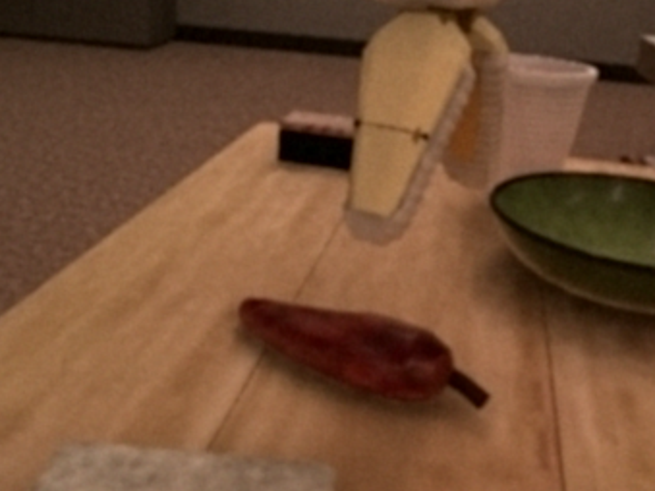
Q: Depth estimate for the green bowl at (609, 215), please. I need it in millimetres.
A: 654 millimetres
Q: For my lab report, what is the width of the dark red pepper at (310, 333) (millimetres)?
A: 41 millimetres
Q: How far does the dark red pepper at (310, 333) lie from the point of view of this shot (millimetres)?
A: 424 millimetres
